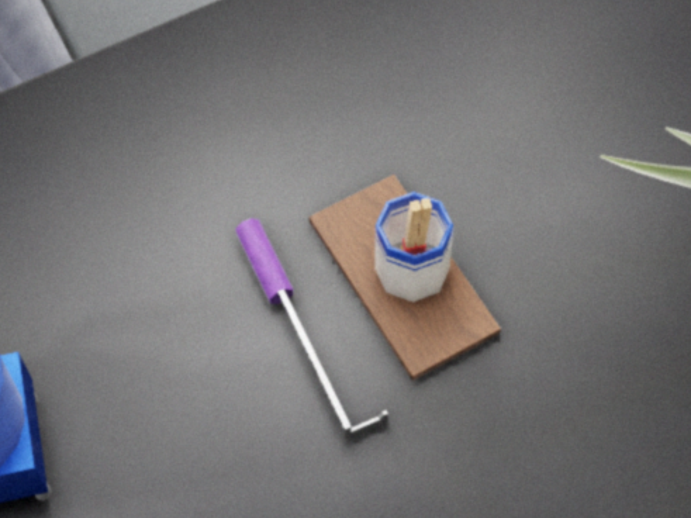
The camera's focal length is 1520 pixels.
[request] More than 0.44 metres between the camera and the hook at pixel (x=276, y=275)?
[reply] Yep
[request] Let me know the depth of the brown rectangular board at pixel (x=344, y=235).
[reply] 1.116 metres
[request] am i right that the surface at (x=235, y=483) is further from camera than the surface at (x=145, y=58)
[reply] Nope
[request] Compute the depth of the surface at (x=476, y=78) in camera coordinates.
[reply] 1.191 metres
